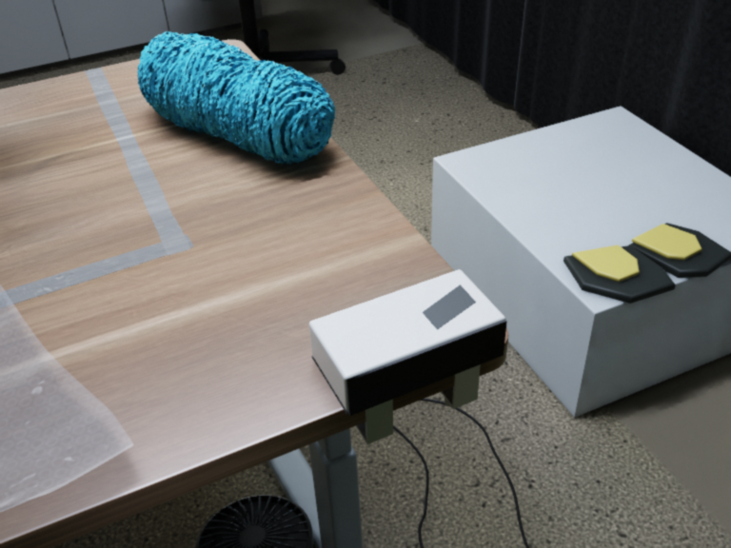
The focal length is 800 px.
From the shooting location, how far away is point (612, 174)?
186.9cm

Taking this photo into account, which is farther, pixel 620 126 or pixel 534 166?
pixel 620 126

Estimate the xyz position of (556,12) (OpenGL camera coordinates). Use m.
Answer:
(0.560, 0.767, -2.345)

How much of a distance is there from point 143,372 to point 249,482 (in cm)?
100.1

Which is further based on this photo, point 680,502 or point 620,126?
point 620,126

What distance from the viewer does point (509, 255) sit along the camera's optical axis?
1.745m

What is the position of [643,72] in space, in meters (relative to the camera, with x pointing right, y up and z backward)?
(0.728, 0.526, -2.087)

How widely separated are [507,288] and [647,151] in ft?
1.682

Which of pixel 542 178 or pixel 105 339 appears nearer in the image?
pixel 105 339

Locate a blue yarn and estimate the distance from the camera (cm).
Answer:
(244, 103), 85.9 cm

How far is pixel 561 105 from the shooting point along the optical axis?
246.0 centimetres

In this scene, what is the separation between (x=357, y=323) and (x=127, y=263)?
26.8cm

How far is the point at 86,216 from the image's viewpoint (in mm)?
835

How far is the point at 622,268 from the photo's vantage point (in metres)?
1.553

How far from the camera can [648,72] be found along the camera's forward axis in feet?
6.798

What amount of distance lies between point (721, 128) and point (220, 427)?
167.7 centimetres

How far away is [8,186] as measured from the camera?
0.884 meters

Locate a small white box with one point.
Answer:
(433,340)

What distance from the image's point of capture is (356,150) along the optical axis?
8.458ft
